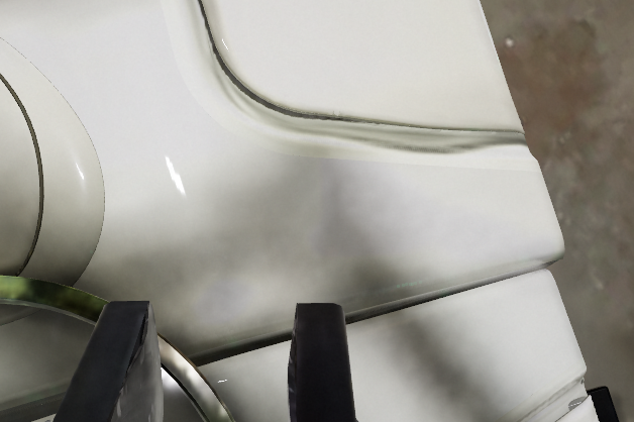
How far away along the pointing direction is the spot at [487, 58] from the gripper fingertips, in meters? 0.273 m
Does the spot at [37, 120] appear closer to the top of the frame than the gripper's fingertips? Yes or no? yes
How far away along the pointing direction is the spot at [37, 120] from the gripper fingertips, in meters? 0.179 m
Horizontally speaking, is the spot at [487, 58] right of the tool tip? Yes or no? yes
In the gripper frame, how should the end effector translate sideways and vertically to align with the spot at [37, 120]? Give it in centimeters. 8.1 cm left / 1.5 cm down
